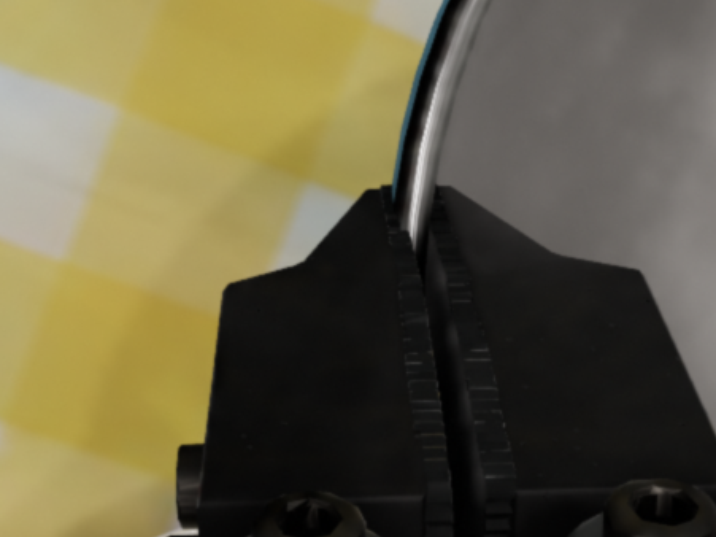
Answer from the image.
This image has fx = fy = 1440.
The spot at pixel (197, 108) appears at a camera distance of 22.5 centimetres.
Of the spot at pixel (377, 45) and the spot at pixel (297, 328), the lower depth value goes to the spot at pixel (297, 328).
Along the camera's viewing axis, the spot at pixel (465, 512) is 8.9 centimetres out.
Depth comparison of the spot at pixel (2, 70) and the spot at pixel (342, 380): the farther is the spot at pixel (2, 70).
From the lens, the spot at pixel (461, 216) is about 11.8 centimetres away.
